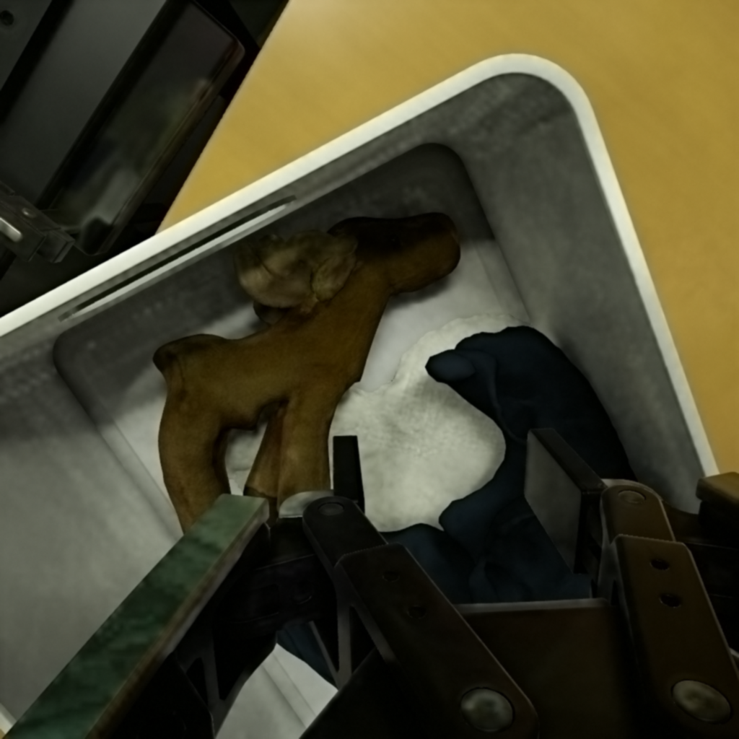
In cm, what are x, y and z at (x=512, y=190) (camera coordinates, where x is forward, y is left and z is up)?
(26.5, -6.4, 8.1)

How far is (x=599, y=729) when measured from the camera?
0.073 meters

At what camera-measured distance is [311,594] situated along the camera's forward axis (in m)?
0.117

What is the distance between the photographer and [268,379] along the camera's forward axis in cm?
29.5

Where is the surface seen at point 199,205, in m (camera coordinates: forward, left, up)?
(0.331, 0.095, 0.092)

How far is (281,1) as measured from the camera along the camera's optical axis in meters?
0.958

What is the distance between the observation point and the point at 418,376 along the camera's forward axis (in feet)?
1.155

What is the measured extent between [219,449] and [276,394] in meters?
0.054

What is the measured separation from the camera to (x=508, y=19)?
308 mm

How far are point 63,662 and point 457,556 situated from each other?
0.678ft

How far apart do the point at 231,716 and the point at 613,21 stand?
454mm

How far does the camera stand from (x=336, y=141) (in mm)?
172

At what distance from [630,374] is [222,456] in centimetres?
21.3

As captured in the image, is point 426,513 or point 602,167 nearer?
point 602,167

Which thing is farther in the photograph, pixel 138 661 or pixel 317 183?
pixel 317 183

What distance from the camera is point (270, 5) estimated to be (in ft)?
3.146

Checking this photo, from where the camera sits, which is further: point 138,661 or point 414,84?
point 414,84

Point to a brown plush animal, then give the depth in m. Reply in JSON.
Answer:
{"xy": [365, 255], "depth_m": 0.285}
